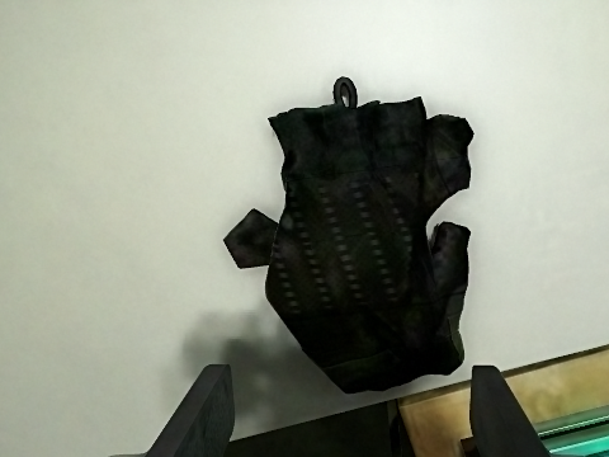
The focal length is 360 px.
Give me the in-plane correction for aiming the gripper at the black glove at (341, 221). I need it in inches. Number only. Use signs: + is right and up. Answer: [-0.3, 1.1]
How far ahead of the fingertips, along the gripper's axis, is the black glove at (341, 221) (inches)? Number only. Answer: 3.6
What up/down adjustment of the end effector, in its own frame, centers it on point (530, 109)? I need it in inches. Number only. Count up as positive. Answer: 3.4
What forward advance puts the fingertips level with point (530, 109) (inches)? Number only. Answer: 4.5
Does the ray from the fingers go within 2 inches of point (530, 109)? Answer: no
